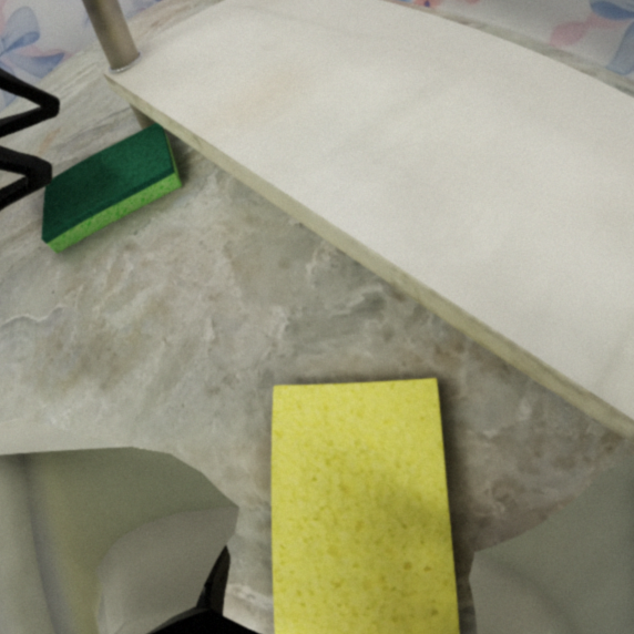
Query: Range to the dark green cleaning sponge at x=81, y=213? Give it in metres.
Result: roughly 0.275 metres
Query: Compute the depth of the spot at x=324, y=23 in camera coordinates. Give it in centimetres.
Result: roughly 26.3 centimetres
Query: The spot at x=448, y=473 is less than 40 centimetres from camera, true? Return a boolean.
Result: true
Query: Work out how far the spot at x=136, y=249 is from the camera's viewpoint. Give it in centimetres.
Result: roughly 27.6 centimetres
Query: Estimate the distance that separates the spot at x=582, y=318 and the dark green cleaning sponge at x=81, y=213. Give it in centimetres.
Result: roughly 31.1 centimetres
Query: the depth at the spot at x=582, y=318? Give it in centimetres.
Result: roughly 13.6 centimetres
